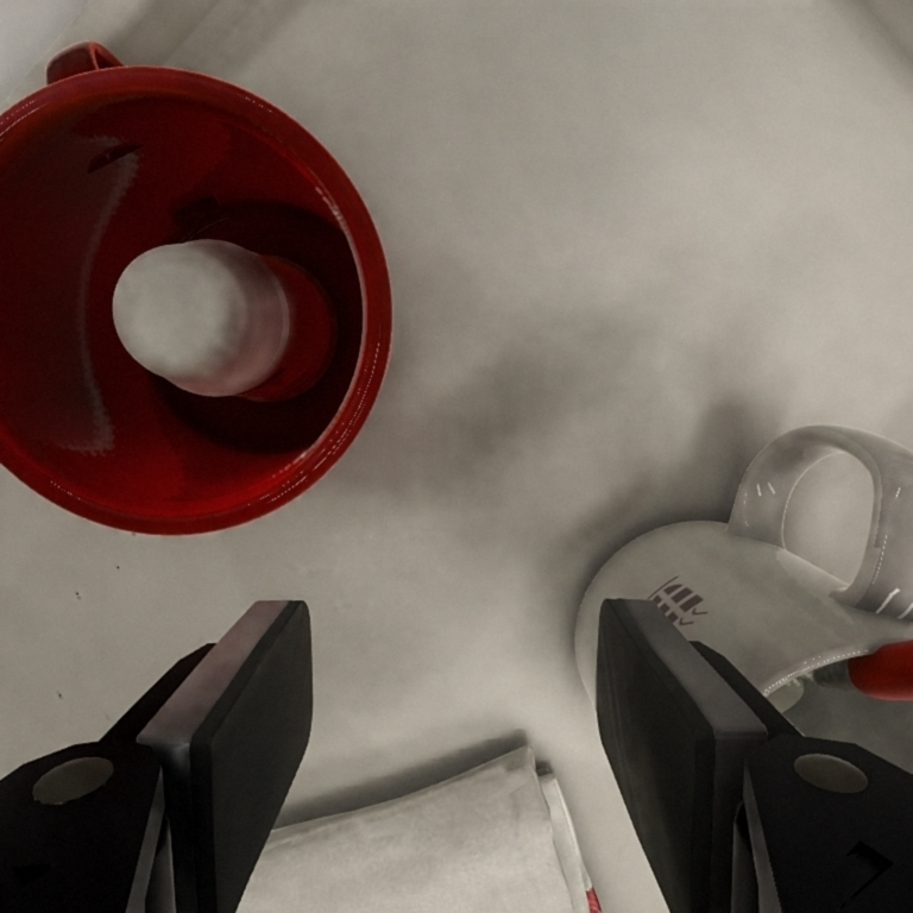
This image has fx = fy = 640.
Are my finger tips less than 400mm off from point (352,55)? Write 1 for yes and 0 for no.
Answer:
1
For this frame, decide whether the end effector is aligned with the small white container to within 35mm. Write 1 for yes and 0 for no.
Answer:
0
Measure the sideways offset of point (398,665) from the jaws.
Answer:
left by 20mm
Estimate the vertical offset, in the gripper's own frame, from the end-effector axis to point (398,665).
Answer:
down by 61mm
